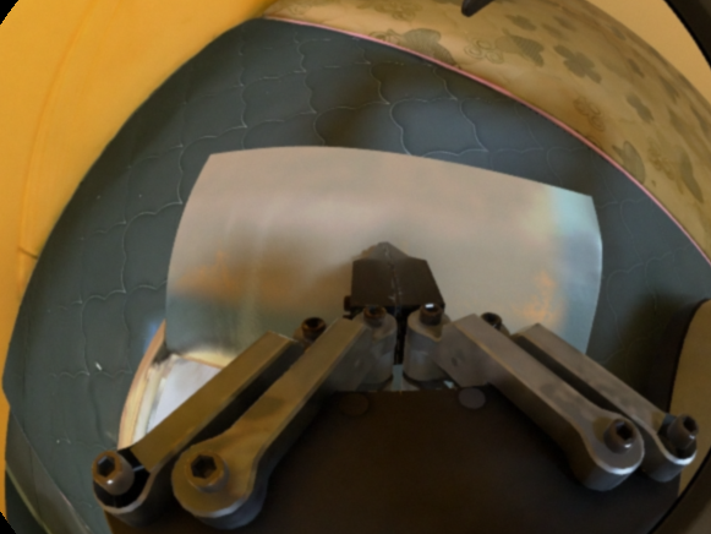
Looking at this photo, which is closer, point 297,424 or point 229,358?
point 297,424

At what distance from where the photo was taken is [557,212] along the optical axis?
130mm

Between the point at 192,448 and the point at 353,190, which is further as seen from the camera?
the point at 353,190

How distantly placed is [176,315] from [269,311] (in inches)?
2.36

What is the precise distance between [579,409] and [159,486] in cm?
5.7

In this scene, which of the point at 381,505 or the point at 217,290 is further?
the point at 217,290

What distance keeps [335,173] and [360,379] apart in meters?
0.115

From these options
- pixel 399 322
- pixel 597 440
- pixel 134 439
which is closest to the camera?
pixel 597 440

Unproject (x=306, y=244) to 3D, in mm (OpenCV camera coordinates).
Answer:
(-22, -10, 136)

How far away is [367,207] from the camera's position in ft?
0.452

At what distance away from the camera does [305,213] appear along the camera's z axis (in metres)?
0.140

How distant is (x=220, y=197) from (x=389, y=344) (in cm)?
13.3

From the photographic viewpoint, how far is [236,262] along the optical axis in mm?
140

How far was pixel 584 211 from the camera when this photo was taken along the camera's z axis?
129 mm

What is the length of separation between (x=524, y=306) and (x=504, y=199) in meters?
0.054

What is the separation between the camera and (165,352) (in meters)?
0.148

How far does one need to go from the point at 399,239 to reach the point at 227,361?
0.104m

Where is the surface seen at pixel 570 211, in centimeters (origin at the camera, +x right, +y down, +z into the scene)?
(11.4, -3.0, 13.0)

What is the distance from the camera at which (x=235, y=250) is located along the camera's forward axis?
141 mm

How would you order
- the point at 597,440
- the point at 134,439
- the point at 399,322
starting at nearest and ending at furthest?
the point at 597,440 → the point at 399,322 → the point at 134,439

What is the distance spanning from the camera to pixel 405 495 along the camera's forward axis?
0.030 m

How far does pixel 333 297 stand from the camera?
131 mm

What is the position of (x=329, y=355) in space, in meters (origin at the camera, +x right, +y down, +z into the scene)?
(-0.004, 0.014, 0.046)
